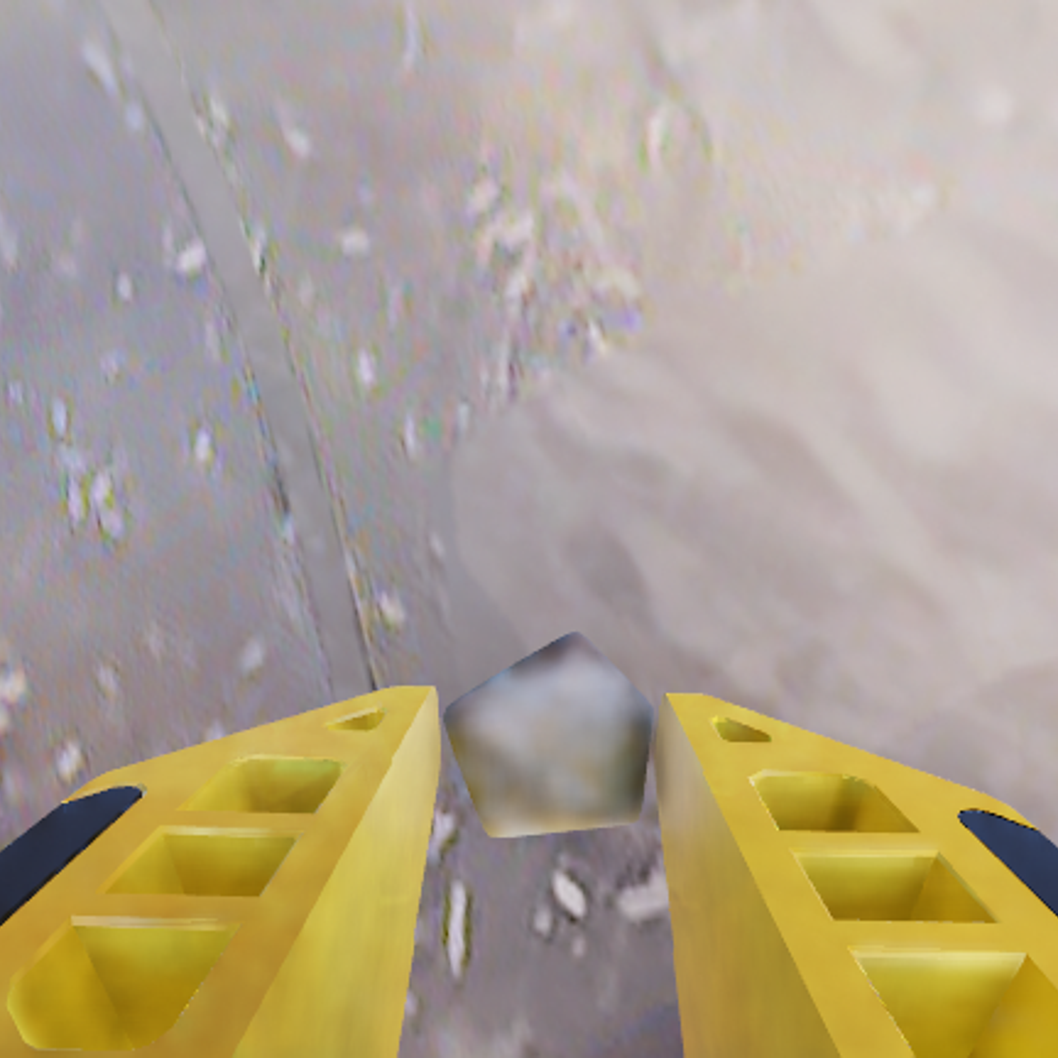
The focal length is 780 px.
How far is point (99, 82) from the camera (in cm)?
21.4
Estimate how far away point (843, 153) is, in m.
0.17
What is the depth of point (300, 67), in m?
0.20
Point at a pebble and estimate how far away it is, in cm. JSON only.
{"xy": [535, 757], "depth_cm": 9.6}
